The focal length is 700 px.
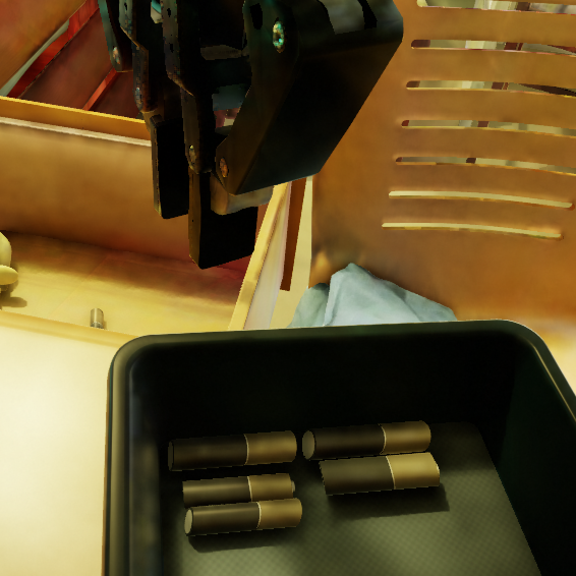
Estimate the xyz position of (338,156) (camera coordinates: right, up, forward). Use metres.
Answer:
(0.055, 0.145, 0.775)

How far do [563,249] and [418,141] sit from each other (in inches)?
8.81

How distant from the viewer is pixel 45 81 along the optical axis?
4.373 feet

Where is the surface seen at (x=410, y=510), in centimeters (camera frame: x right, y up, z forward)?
(4.8, -8.8, 27.7)

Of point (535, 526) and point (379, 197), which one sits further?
point (379, 197)

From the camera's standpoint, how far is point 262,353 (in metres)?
0.27

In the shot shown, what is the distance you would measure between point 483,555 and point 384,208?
57.8 centimetres

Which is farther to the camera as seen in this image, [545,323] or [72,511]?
[545,323]

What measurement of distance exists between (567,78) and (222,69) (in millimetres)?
659

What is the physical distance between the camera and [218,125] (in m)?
1.68

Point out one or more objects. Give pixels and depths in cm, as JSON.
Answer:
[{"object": "large battery", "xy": [189, 460], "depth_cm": 26.9}]

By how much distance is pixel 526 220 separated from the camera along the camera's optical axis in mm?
820

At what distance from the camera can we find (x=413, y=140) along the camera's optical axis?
772 millimetres

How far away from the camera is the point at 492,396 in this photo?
30.2cm

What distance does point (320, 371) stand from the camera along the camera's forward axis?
283mm

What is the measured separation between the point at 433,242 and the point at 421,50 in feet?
0.73

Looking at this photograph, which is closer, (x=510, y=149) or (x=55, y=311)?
(x=55, y=311)

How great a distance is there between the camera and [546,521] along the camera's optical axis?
265 mm
